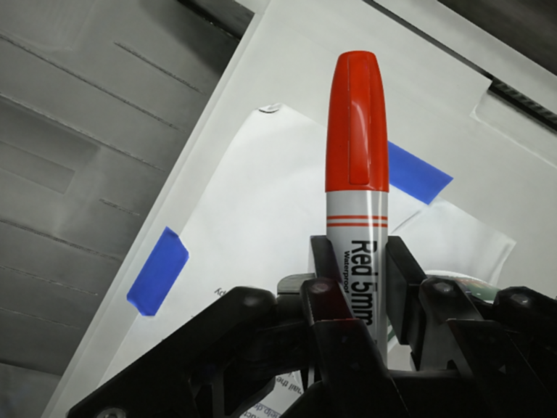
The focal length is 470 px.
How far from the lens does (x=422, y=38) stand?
299 millimetres

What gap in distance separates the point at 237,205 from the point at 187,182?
0.121 ft

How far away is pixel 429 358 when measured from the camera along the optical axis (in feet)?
0.38

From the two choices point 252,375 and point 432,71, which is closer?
point 252,375

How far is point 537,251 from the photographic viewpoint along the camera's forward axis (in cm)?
32.2

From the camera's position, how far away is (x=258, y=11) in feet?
0.98

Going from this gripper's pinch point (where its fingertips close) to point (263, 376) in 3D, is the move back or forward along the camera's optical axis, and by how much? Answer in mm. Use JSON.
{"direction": "back", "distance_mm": 51}

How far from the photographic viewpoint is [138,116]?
38.0 centimetres

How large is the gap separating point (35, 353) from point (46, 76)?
0.24 metres

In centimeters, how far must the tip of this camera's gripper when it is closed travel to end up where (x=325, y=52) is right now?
17.5

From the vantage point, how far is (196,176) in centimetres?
31.3

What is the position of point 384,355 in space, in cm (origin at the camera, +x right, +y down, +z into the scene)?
(3.6, 4.9, 15.7)

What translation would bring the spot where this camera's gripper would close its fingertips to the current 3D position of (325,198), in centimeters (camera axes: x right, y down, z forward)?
(0.4, -2.6, 14.3)

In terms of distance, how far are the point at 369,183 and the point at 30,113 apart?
299mm

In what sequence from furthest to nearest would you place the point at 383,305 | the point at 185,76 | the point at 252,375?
the point at 185,76
the point at 383,305
the point at 252,375

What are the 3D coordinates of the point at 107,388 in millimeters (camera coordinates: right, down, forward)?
(-32, 34, 88)

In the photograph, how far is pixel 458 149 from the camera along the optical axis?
31.0 cm

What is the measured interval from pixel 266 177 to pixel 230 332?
21.2cm

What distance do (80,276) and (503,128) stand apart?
36.0 cm

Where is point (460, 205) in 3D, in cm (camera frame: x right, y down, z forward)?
(12.3, -0.2, 31.6)

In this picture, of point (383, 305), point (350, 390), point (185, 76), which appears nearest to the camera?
point (350, 390)

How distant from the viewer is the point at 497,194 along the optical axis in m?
0.32

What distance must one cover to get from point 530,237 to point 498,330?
0.25 meters

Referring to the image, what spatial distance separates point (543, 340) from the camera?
124mm

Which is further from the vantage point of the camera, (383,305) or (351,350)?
(383,305)

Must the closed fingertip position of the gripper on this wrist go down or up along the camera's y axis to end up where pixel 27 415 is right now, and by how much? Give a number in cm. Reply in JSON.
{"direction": "down", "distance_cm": 15.6}

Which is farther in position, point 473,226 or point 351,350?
point 473,226
